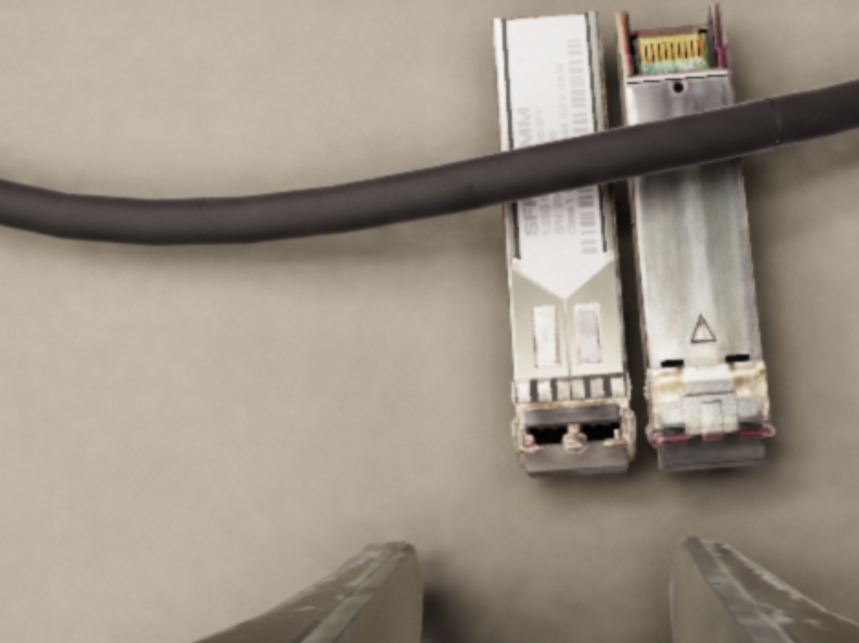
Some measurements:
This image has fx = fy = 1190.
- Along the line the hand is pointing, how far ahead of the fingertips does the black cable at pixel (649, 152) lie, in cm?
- 3.1 cm
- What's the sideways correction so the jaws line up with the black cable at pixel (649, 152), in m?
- right by 0.012 m
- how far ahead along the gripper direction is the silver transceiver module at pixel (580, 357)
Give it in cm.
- 1.8 cm
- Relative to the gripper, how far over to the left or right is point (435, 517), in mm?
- left by 14 mm
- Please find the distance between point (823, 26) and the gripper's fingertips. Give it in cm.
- 7.7 cm
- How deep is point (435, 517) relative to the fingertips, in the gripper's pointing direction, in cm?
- 1.0 cm
